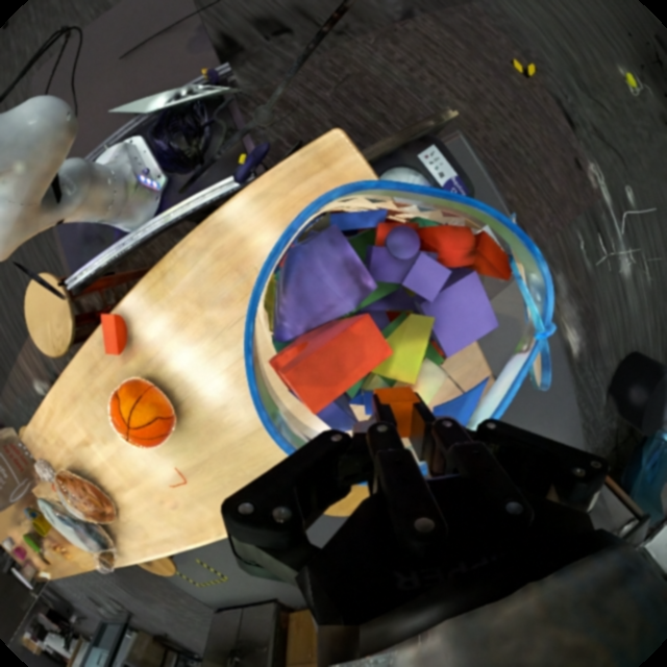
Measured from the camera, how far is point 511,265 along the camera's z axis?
28.1 centimetres

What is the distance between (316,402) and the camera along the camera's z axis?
0.21 m

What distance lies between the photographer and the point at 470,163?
131.3 centimetres

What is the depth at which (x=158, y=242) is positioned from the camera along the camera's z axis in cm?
139.2

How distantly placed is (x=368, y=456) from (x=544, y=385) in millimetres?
312

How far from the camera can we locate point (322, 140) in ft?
1.47

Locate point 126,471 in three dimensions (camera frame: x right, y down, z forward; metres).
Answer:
(-0.523, 0.349, 0.613)

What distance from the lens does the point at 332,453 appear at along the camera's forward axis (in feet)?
0.34

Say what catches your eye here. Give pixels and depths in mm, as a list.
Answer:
- plush basketball (141,409): 464 mm
- red block (307,363): 211 mm
- yellow block (409,355): 303 mm
- purple block (317,275): 269 mm
- small orange cube (397,395): 153 mm

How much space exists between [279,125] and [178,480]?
150.1 cm

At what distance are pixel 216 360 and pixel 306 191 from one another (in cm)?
33.5

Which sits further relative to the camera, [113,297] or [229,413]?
[113,297]

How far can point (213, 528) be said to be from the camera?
656mm

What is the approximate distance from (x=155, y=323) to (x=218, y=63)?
1.982 ft

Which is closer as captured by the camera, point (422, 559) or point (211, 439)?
point (422, 559)

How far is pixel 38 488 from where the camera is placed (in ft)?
2.17

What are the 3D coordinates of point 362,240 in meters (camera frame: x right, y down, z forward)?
(0.031, -0.101, 0.327)

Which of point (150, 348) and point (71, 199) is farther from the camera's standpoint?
point (150, 348)
